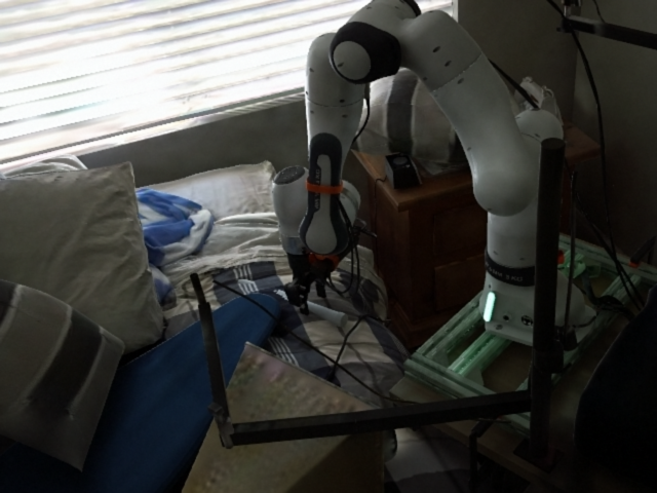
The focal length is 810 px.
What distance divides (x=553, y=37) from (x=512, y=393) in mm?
1856

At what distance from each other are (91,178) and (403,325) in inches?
46.21

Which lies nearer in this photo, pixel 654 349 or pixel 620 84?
pixel 654 349

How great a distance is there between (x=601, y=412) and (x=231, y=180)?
4.475 feet

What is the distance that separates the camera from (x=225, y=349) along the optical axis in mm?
1705

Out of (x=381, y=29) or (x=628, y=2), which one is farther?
(x=628, y=2)

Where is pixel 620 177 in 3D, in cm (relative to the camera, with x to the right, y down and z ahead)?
(96.6, -22.9, 268.3)

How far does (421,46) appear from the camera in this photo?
1317 mm

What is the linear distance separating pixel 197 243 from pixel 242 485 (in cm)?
101.3

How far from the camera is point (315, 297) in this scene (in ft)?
6.182

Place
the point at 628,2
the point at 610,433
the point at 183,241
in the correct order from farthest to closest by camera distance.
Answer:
the point at 628,2, the point at 183,241, the point at 610,433

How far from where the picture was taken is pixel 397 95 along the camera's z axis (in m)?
2.290

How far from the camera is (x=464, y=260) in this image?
2504 millimetres

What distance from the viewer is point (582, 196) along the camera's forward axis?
9.701 feet

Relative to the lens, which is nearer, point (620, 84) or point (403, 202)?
point (403, 202)

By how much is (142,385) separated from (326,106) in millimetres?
675

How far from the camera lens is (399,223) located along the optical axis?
2.446 metres

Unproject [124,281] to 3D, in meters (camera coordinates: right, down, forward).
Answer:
(-0.438, 0.076, 1.745)

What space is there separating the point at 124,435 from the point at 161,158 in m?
1.141

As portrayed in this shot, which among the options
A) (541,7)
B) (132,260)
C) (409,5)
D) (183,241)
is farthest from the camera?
(541,7)

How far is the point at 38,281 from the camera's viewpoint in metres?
1.685

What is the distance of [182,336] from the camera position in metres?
1.760

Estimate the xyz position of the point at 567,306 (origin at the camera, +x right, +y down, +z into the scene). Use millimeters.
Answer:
(346, 87, 1175)
